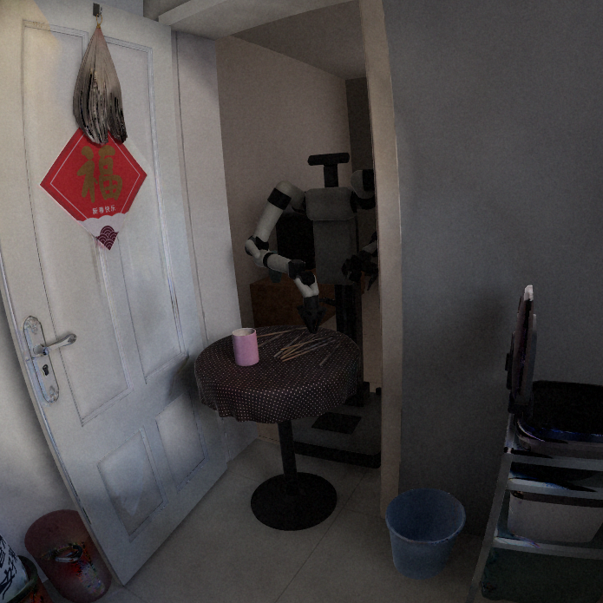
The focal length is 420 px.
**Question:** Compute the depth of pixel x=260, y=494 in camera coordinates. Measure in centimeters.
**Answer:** 173.6

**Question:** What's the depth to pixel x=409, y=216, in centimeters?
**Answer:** 117.6

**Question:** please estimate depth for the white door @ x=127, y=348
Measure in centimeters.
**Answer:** 133.3

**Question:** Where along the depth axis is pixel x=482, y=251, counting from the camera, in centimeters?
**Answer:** 109.8

